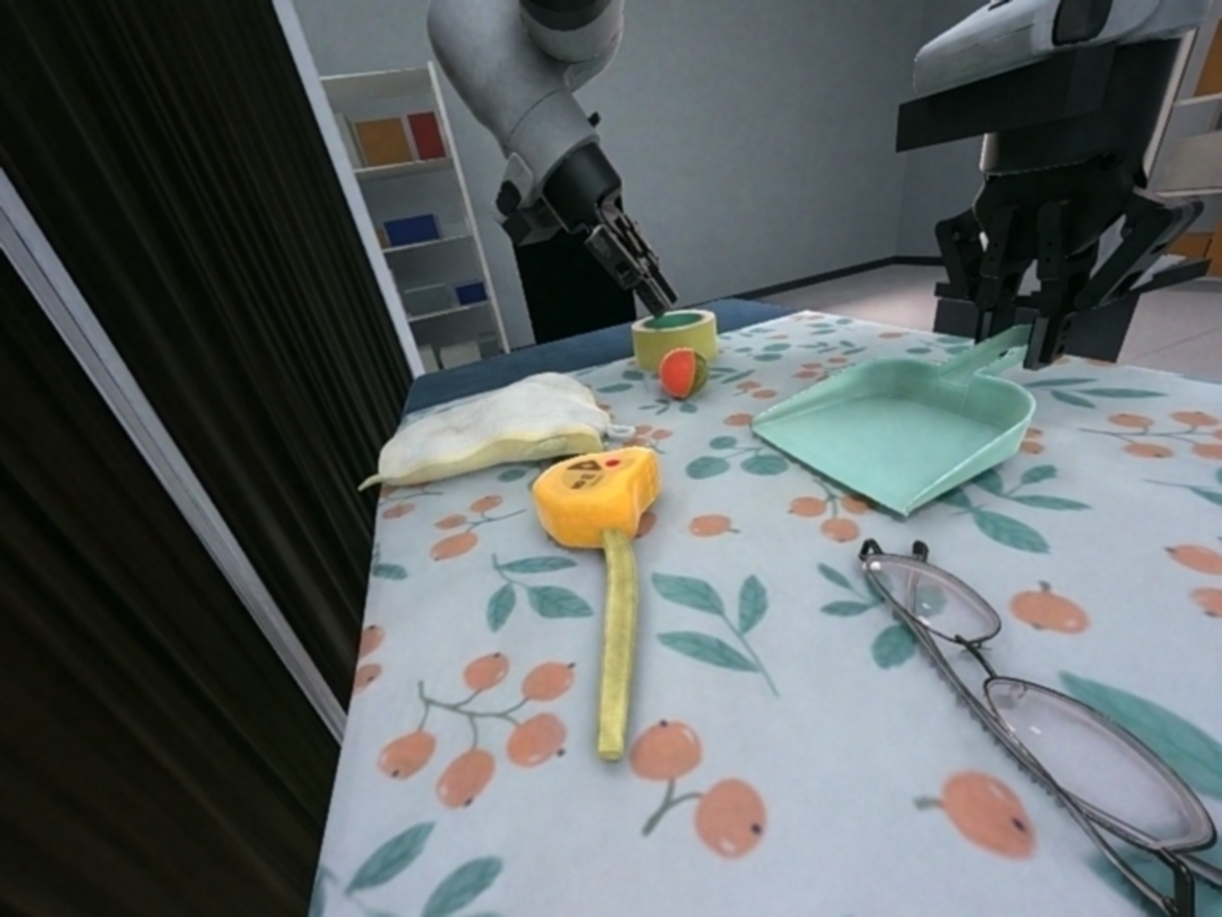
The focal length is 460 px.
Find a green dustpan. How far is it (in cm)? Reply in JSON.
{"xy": [872, 433], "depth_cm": 32.7}
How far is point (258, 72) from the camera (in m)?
0.733
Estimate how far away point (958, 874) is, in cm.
12.9
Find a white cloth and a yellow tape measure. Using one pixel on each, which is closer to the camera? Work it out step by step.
White cloth: pixel (565, 408), depth ≈ 42.5 cm
Yellow tape measure: pixel (564, 505), depth ≈ 26.5 cm
Compare the depths: 26.5 < 42.5
Closer to the camera: yellow tape measure
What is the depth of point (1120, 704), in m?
0.160
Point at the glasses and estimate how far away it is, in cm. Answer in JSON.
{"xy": [1178, 825], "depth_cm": 12.2}
